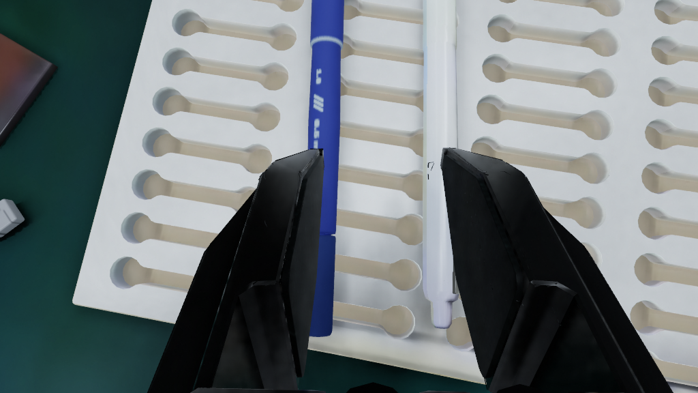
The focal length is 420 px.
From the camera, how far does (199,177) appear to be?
0.487 feet

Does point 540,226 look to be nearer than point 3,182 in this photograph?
Yes

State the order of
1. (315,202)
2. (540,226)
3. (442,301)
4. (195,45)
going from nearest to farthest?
1. (540,226)
2. (315,202)
3. (442,301)
4. (195,45)

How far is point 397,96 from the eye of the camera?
15.9 cm

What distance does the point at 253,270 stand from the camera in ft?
0.18

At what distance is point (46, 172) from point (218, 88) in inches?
3.03

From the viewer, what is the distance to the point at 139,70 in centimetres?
15.5

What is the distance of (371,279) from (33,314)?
4.92 inches

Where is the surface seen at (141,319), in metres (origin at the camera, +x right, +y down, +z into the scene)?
(-0.076, 0.045, 0.153)

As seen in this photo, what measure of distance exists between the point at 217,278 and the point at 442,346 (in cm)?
9.7

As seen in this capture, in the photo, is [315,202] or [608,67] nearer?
[315,202]

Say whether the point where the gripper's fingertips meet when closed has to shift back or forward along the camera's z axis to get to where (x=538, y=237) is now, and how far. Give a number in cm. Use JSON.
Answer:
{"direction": "back", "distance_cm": 4.4}

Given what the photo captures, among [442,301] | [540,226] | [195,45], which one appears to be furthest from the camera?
[195,45]

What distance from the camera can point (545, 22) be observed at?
0.15 meters

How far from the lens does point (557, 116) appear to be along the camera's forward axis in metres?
0.15

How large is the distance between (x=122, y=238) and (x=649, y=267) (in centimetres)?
18.4

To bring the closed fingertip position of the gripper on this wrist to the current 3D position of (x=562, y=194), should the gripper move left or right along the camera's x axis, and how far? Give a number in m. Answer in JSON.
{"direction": "right", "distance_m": 0.065}

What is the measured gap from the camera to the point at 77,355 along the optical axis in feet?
0.50

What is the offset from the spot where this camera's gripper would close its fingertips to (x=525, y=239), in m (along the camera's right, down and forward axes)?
(0.017, 0.016, -0.045)

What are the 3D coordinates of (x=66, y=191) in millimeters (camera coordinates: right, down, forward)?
(-109, -2, 161)

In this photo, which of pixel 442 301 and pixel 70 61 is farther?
pixel 70 61

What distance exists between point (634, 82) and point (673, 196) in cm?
4.2

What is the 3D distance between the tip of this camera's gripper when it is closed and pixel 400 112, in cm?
5.0

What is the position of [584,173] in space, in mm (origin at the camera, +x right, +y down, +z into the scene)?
(85, -8, 152)

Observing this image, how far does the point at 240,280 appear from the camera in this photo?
0.06 meters

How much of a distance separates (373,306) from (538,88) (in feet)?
0.32

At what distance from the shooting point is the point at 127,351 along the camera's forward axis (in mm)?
151
